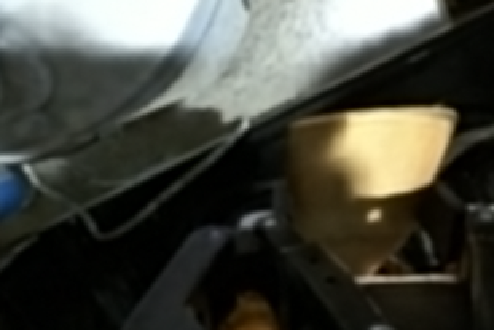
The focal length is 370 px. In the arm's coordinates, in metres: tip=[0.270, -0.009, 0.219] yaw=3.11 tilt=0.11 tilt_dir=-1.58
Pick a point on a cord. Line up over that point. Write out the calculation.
Cord: pixel (113, 233)
Going straight down, the gripper lands at: (312, 122)
Error right in the picture ≈ -0.209 m
Error up in the picture ≈ -0.102 m
Picture right, in the arm's axes = (cos(yaw), sin(yaw)) = (cos(3.11), sin(3.11)) = (-1.000, 0.032)
Picture up, in the arm's axes = (-sin(yaw), cos(yaw)) = (-0.032, -1.000)
Move = error right × picture right + error up × picture up = -0.209 × (-1.000, 0.032) + (-0.102) × (-0.032, -1.000) = (0.212, 0.095) m
Goal = tip + move = (0.270, -0.009) + (0.212, 0.095) = (0.482, 0.086) m
Length of the move = √(0.212² + 0.095²) = 0.232 m
Lined up to begin with (within 0.02 m)? 0.232 ≥ 0.02, so no
